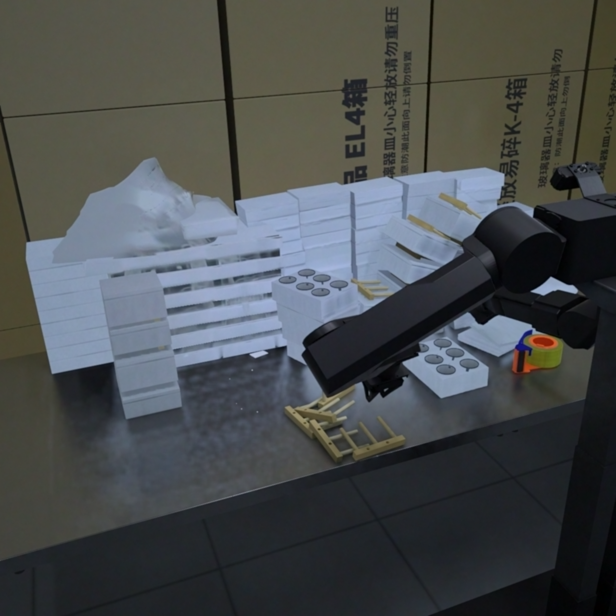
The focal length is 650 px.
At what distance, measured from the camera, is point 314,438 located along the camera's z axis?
1596mm

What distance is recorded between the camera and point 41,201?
1901 millimetres

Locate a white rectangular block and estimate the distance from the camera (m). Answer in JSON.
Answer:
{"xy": [439, 249], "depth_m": 1.971}

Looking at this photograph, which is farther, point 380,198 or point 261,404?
point 380,198

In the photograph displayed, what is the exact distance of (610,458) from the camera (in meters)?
1.219

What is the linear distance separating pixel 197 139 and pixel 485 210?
3.283 ft

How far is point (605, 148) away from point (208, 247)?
5.547 ft

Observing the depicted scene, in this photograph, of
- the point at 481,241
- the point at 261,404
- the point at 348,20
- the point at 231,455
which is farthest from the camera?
the point at 348,20

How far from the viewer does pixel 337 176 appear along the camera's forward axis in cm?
220.8

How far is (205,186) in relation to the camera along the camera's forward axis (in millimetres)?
2058

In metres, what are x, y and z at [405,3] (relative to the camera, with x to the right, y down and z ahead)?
(0.309, -0.960, 2.065)

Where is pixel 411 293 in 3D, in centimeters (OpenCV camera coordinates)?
(17.3, -2.4, 109.5)

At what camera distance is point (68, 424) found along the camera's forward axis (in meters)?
1.686

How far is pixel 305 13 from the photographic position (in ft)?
6.451

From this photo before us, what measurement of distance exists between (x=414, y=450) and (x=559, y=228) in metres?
0.669

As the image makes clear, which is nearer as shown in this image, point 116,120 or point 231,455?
point 231,455

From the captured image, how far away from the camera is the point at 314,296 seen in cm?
177.4

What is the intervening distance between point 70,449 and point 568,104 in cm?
207.3
